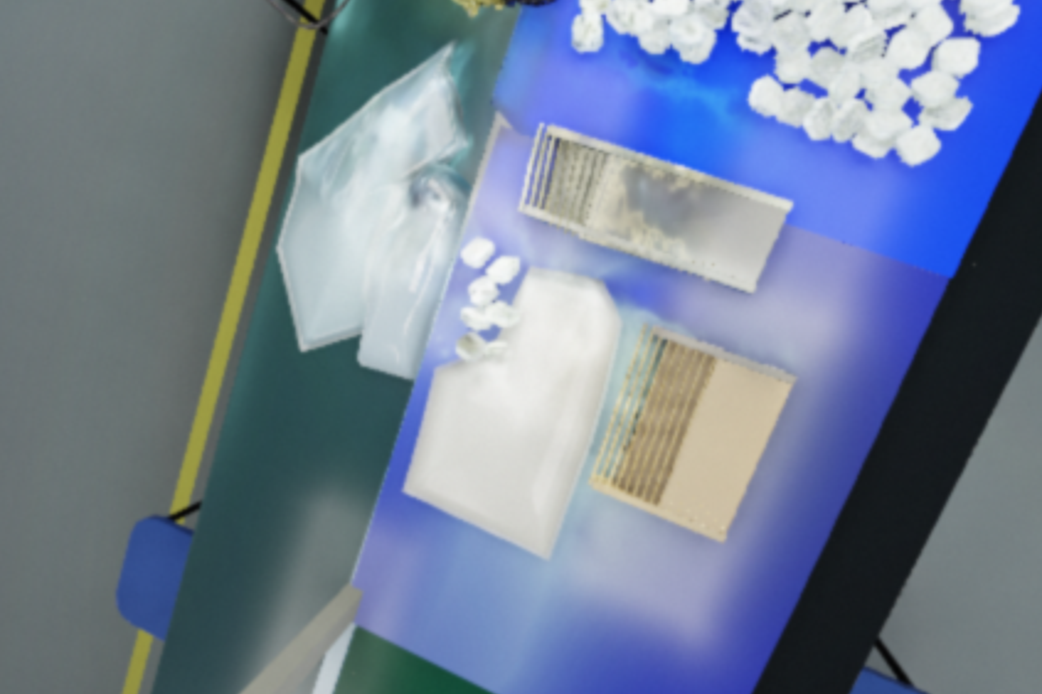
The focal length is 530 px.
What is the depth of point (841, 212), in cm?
73.9
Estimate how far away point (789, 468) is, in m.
0.783
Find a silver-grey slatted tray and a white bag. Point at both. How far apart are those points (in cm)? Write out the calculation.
Silver-grey slatted tray: at (698, 244), depth ≈ 74.6 cm
White bag: at (553, 380), depth ≈ 79.6 cm
Offset across the image ≈ 28.3 cm
Depth offset = 79.6 - 74.6 = 5.0 cm
Total distance = √(offset across the image² + depth offset²) = √(28.3² + 5.0²) = 28.7 cm
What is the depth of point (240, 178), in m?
1.756
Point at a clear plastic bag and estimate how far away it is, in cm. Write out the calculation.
Pixel: (321, 252)
Opposite edges: (293, 312), (440, 49)
Span in the image = √((440 - 293)² + (312 - 49)²) = 301 px
Actual span ≈ 51.3 cm
Distance from the camera = focal length × actual span / span in the image = 530 × 51.3 / 301 = 90.3 cm
